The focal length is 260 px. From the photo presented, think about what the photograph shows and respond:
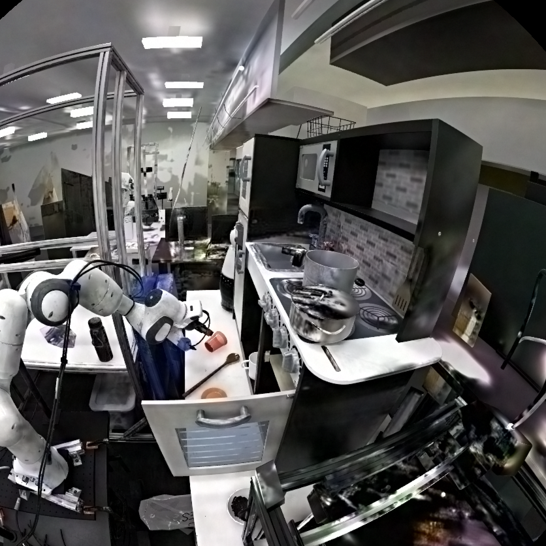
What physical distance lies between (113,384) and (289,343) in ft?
4.929

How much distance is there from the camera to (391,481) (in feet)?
0.920

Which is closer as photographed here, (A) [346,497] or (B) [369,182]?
(A) [346,497]

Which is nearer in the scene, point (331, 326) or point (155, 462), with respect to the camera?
point (331, 326)

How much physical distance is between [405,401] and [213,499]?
636 millimetres

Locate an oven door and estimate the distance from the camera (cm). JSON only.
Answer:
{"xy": [253, 425], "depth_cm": 45.6}

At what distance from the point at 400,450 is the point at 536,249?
0.559 metres

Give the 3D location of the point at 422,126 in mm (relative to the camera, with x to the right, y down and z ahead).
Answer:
(228, -224, 303)

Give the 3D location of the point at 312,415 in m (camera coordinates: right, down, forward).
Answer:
(0.081, 0.277, 0.450)

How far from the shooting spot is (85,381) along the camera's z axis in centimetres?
166.6

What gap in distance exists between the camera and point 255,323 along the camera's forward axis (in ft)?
3.453

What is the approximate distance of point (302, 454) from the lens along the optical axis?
52.5 cm

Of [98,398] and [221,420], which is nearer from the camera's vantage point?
[221,420]

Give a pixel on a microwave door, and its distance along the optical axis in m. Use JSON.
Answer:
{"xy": [310, 170], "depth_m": 0.747}

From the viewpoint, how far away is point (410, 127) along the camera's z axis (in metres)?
0.329

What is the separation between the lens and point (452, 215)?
1.117ft

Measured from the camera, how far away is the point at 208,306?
4.779ft

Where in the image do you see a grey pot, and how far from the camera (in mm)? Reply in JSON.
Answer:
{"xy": [325, 264], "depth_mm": 621}

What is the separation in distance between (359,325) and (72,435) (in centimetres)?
104.0

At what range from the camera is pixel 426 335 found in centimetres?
44.4
